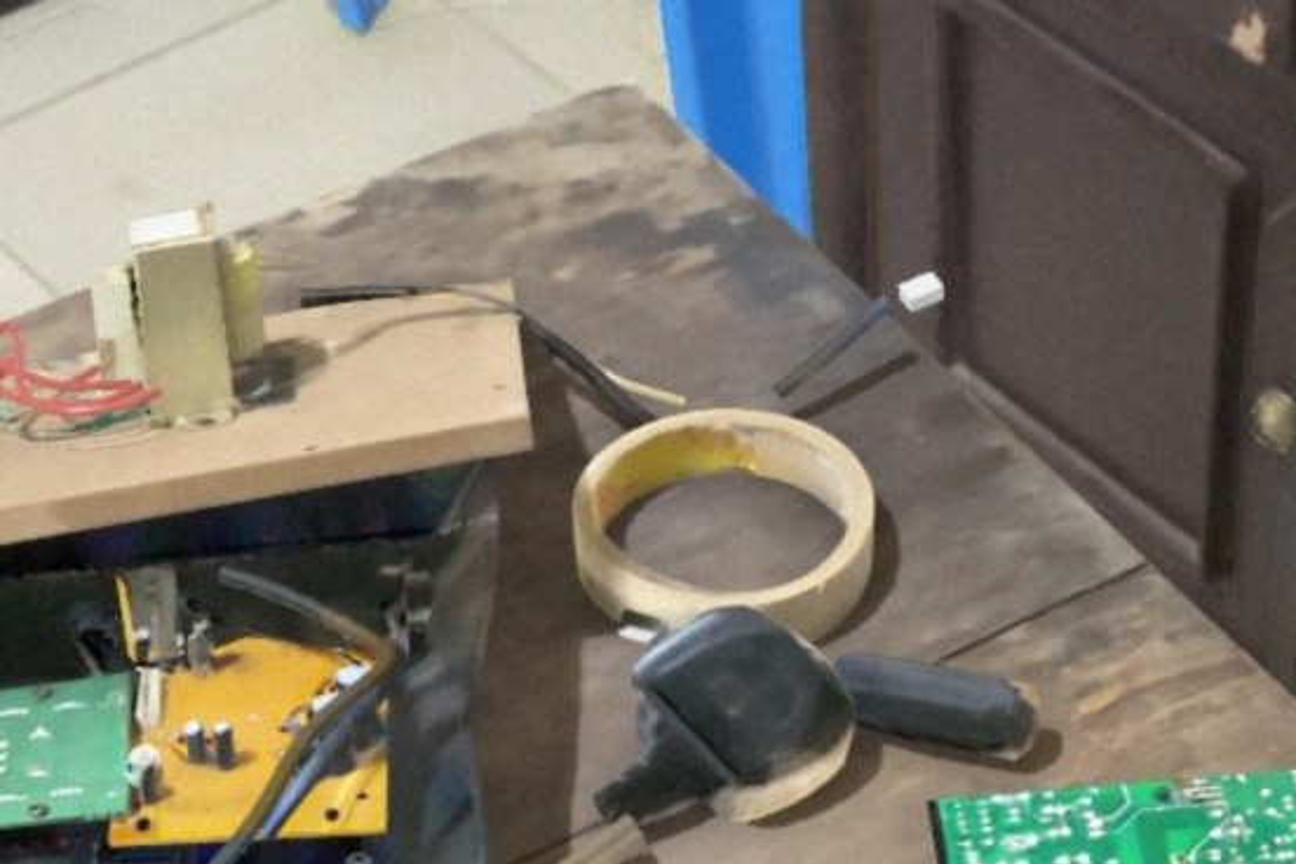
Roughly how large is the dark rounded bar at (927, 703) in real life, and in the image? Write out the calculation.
Real size ≈ 5.5 cm
Edge pixels: (845, 687), (1039, 726)
Apparent size = √((1039 − 845)² + (726 − 687)²) = 198 px
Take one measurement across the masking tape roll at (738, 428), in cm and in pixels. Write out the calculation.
Real size ≈ 8.8 cm
Edge pixels: (573, 503), (872, 536)
Apparent size = √((872 − 573)² + (536 − 503)²) = 301 px
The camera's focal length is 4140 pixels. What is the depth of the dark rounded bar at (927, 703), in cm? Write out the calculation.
Depth = focal length × real size / apparent size = 4140 × 5.5 / 198 = 115.0 cm
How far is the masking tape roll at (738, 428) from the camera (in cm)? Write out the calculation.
Depth = focal length × real size / apparent size = 4140 × 8.8 / 301 = 121.0 cm
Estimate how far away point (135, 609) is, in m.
1.128
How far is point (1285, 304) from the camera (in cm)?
159.0
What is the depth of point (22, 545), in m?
1.159
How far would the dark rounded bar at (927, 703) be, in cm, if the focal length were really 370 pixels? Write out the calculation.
Depth = focal length × real size / apparent size = 370 × 5.5 / 198 = 10.3 cm
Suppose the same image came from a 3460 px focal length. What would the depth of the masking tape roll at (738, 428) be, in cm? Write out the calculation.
Depth = focal length × real size / apparent size = 3460 × 8.8 / 301 = 101.2 cm
